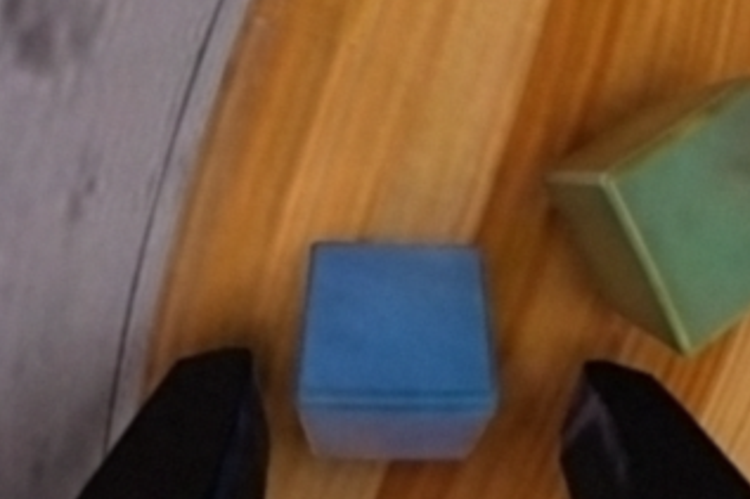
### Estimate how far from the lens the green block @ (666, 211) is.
6.3 cm.

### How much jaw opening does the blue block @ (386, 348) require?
2.9 cm.

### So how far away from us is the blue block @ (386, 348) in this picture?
7.9 cm.

